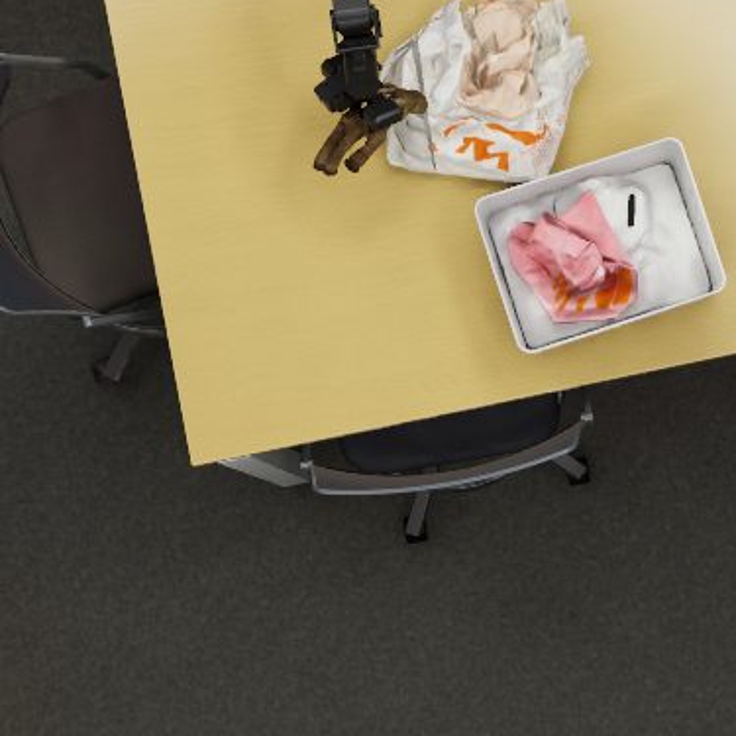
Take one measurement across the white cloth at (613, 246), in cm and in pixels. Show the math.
Actual span: about 35.0 cm
Edge pixels: (508, 282), (690, 221)
Apparent span = sqrt((690 - 508)^2 + (282 - 221)^2) = 192 px
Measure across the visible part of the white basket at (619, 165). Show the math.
Actual span: about 39.9 cm
Edge pixels: (496, 280), (704, 211)
Apparent span = sqrt((704 - 496)^2 + (280 - 211)^2) = 219 px
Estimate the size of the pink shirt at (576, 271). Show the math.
Actual span: about 21.5 cm
Edge pixels: (543, 214), (603, 319)
Apparent span = sqrt((603 - 543)^2 + (319 - 214)^2) = 121 px
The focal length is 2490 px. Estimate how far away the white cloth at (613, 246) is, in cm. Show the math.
Distance from the camera = focal length * actual span / apparent span = 2490 * 35.0 / 192 = 453.9 cm
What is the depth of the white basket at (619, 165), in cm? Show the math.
Distance from the camera = focal length * actual span / apparent span = 2490 * 39.9 / 219 = 453.7 cm
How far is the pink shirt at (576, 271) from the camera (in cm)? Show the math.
Distance from the camera = focal length * actual span / apparent span = 2490 * 21.5 / 121 = 442.4 cm
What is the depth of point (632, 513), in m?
5.451
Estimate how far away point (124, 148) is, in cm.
475.1
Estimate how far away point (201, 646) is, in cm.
540.2
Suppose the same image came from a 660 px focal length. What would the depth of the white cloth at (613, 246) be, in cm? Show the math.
Distance from the camera = focal length * actual span / apparent span = 660 * 35.0 / 192 = 120.3 cm
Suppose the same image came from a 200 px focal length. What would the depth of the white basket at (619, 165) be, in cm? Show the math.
Distance from the camera = focal length * actual span / apparent span = 200 * 39.9 / 219 = 36.4 cm
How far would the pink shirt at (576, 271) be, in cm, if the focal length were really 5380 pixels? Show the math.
Distance from the camera = focal length * actual span / apparent span = 5380 * 21.5 / 121 = 956.0 cm
